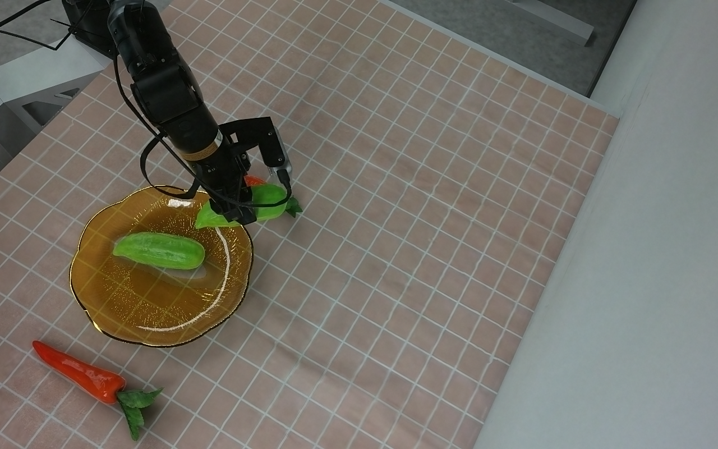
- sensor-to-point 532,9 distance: 91 inches
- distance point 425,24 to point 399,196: 15 inches
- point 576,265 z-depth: 34 inches
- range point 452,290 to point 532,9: 64 inches
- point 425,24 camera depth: 49 inches
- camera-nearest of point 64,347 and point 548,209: Point 64,347
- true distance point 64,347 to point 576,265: 27 inches
